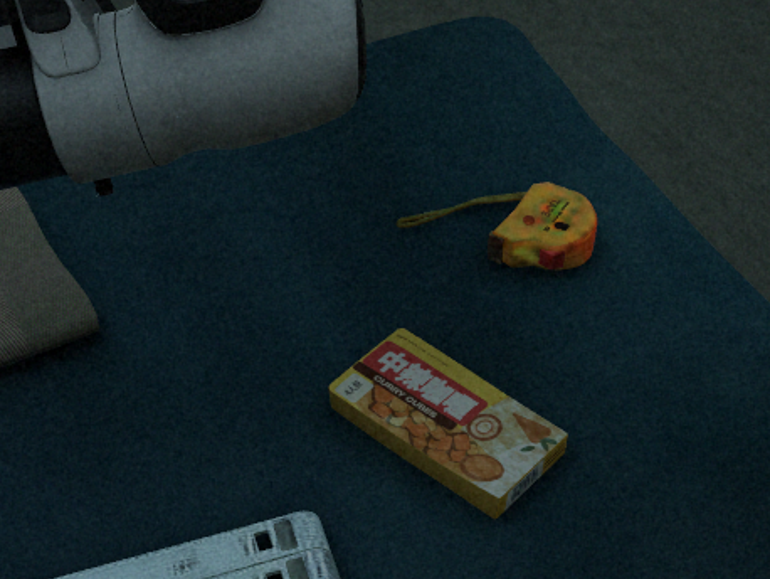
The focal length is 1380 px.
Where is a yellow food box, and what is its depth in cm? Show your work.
Location: (453, 413)
Edge pixels: (358, 360), (536, 479)
Span in pixels = sqrt((536 - 358)^2 + (479 - 360)^2) = 214 px
Actual span ≈ 15.6 cm
Distance from the camera = focal length * actual span / span in pixels = 1380 * 15.6 / 214 = 100.6 cm
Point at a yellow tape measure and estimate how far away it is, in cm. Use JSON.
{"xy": [564, 241], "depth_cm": 105.9}
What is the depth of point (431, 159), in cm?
117.1
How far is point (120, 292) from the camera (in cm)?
104.7
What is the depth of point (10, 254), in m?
1.054
